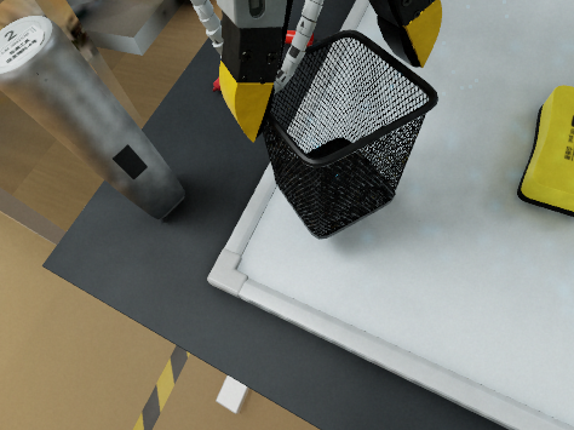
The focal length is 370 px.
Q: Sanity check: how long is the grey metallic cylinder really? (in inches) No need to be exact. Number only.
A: 8
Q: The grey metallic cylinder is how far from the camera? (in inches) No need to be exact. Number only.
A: 8
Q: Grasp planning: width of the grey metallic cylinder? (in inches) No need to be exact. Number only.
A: 2
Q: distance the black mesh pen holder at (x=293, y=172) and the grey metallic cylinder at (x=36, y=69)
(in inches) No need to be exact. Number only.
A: 6
